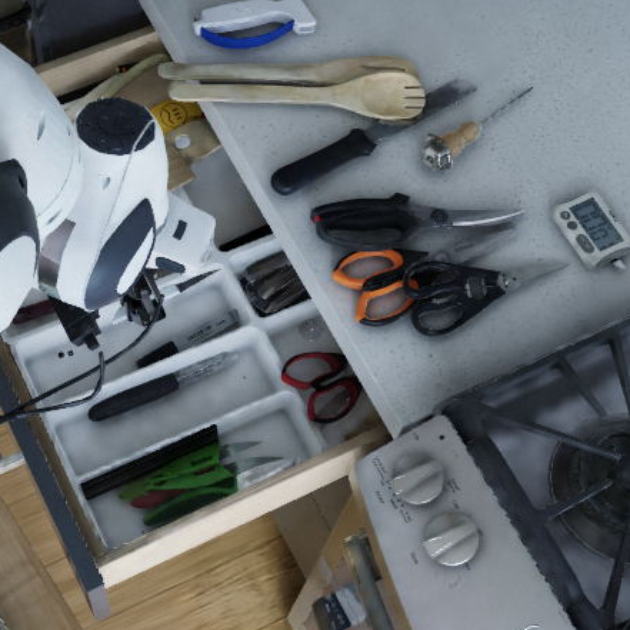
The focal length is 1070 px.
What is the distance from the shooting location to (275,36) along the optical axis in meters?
1.33

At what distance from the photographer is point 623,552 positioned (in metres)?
1.05

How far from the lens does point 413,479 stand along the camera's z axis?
105.6 cm

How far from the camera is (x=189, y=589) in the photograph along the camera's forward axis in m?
1.91

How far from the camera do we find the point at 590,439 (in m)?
1.14

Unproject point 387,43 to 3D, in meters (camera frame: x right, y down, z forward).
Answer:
(0.085, -0.326, 1.357)

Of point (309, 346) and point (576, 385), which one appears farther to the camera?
point (309, 346)

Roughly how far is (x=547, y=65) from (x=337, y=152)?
0.999ft

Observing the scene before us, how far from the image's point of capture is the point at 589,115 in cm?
134.6

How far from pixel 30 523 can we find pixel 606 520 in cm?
116.7

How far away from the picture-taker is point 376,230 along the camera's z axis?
123.4cm

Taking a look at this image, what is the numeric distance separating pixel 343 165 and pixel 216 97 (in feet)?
0.55

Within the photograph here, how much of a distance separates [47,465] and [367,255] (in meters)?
0.42

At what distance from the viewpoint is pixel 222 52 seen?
1321 millimetres

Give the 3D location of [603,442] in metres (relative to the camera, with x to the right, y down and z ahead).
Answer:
(0.307, 0.138, 1.167)
